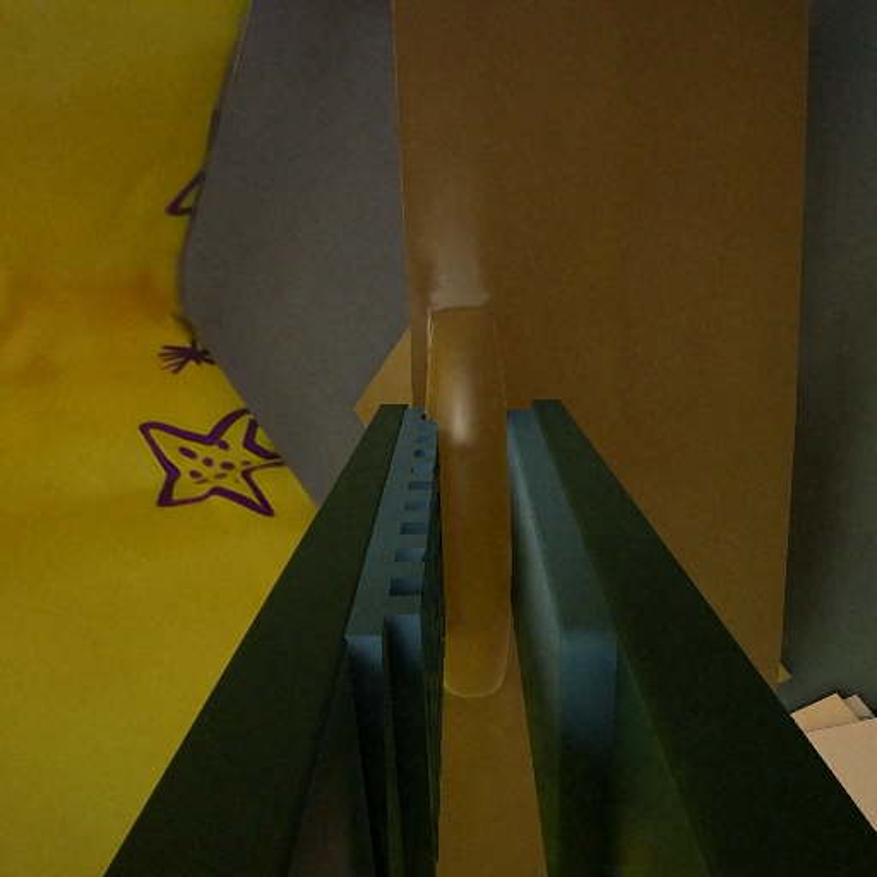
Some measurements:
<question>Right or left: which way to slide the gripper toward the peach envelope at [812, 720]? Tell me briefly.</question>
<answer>Should be right.</answer>
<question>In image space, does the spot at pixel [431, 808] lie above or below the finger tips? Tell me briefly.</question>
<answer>The spot at pixel [431, 808] appears below the finger tips in the 2D image.</answer>
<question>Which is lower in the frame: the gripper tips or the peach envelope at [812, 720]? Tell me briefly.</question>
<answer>The peach envelope at [812, 720] is lower in the frame.</answer>
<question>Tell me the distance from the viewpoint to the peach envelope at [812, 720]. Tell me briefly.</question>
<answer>Maybe 231 millimetres.</answer>
